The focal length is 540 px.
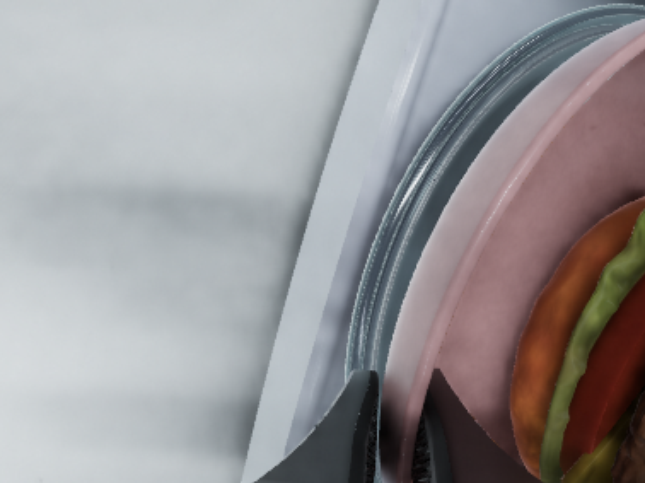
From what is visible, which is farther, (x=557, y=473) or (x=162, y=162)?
(x=162, y=162)

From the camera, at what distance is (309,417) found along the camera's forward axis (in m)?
0.16

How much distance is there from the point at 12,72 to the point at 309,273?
114mm

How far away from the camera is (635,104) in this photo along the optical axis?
127 mm

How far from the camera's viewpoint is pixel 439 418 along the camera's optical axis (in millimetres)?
92

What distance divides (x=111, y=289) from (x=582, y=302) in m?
0.14

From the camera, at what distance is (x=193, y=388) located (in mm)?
194

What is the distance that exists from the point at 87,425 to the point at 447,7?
186 mm

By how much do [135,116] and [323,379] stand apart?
3.96 inches

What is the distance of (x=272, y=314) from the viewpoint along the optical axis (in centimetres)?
19.9

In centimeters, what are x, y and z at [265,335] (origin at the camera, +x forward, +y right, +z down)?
(20.0, -2.2, 3.5)

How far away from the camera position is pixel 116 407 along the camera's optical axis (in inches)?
7.25

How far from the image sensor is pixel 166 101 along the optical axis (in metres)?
0.17

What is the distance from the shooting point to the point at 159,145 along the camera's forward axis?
16.8cm

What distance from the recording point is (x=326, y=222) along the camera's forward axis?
16.2cm

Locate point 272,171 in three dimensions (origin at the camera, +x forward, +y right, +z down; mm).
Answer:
(184, -17, -24)

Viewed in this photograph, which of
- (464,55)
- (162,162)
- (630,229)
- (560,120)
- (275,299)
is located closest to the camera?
(560,120)

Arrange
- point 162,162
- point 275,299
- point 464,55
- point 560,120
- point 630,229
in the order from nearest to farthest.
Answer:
point 560,120
point 630,229
point 464,55
point 162,162
point 275,299

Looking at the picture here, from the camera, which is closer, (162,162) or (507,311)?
(507,311)

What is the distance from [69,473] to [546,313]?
0.18m

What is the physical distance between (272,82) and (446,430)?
129 mm

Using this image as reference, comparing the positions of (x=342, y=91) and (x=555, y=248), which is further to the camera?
(x=342, y=91)

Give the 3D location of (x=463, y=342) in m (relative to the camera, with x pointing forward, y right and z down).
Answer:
(0.132, 0.036, 0.026)
